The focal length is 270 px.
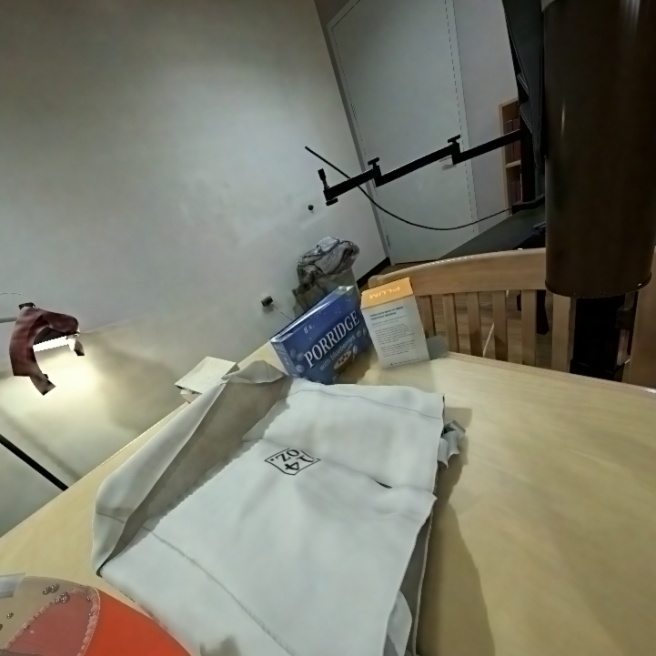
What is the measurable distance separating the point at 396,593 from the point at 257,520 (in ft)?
0.447

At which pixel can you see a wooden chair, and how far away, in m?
(489, 267), 0.497 m

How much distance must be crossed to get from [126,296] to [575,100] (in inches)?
78.25

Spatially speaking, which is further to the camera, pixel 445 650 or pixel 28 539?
pixel 28 539

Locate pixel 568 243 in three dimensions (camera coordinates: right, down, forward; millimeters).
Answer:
(158, -55, 181)

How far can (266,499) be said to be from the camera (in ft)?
0.915

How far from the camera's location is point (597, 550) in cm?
21.5

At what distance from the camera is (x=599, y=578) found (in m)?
0.203

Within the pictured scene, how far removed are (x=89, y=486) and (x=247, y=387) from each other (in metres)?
0.400

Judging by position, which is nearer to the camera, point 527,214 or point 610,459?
point 610,459

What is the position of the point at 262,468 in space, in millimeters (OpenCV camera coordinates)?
(-75, 161, 311)

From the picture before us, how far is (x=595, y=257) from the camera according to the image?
174mm

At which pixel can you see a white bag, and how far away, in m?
(307, 546), 0.222 m

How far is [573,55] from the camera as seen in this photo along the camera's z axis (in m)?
0.141

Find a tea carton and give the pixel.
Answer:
(398,349)

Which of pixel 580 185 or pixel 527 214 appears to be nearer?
pixel 580 185

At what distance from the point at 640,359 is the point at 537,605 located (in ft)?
1.230

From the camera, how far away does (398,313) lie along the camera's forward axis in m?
0.438

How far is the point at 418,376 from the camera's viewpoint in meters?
0.454

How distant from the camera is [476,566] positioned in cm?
23.2
